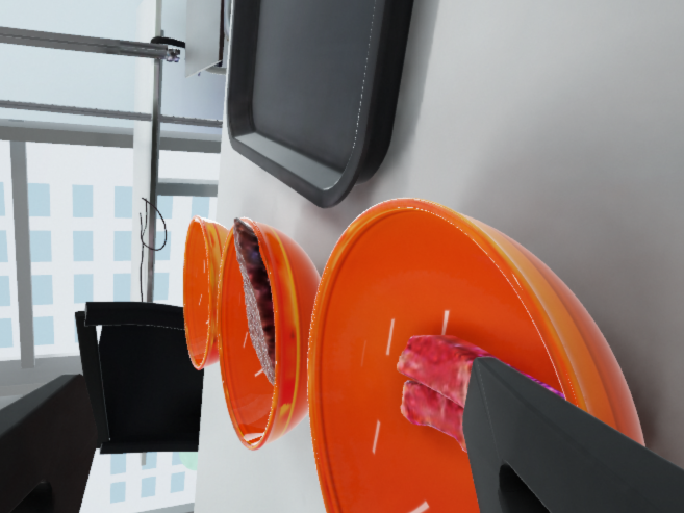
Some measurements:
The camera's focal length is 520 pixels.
Prompt: How far do I need to slide sideways to line up with the point at x=594, y=153? I need it in millimeters.
Response: For the point at x=594, y=153: 98 mm to the right.

Prompt: Does the point at x=251, y=153 sit on the left-hand side of the gripper in this picture? (yes/no)
Response: yes

Prompt: Distance between end-effector fingertips and the point at x=479, y=148? I need it in millimeters.
Response: Roughly 170 mm.

